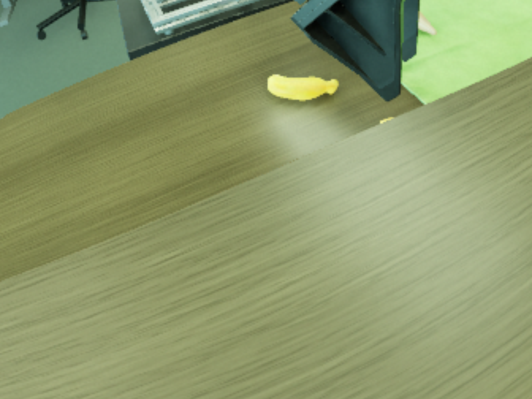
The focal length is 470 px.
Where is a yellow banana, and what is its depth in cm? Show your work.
Location: (292, 87)
Edge pixels: (267, 85), (333, 90)
Apparent span = √((333 - 267)² + (90 - 85)²) = 66 px
Actual span ≈ 6.0 cm
Distance = focal length · actual span / apparent span = 470 · 6.0 / 66 = 42.7 cm
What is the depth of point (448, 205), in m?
0.15
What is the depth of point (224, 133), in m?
0.41
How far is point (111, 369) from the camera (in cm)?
13.9
